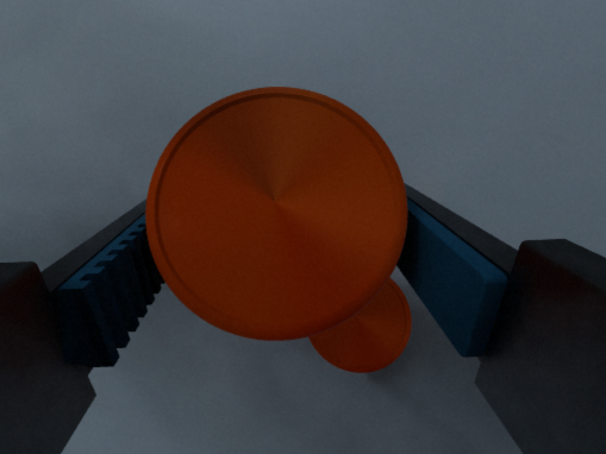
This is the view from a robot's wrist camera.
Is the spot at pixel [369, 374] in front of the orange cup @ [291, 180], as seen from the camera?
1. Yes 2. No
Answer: 2. No
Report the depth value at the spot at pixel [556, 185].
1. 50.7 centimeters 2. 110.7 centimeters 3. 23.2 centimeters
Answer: 3. 23.2 centimeters
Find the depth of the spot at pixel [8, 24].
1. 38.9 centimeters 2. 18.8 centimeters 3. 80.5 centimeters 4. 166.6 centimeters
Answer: 1. 38.9 centimeters
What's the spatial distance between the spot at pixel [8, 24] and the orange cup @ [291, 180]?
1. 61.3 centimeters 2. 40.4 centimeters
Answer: 1. 61.3 centimeters
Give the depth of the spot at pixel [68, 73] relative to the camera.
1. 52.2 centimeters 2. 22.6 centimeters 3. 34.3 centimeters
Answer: 3. 34.3 centimeters
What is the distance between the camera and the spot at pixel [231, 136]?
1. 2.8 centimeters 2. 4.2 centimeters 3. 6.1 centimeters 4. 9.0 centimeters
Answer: 3. 6.1 centimeters
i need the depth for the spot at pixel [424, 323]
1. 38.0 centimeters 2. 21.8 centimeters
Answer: 2. 21.8 centimeters
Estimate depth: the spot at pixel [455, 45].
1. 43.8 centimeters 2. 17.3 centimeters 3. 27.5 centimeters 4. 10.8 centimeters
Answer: 3. 27.5 centimeters
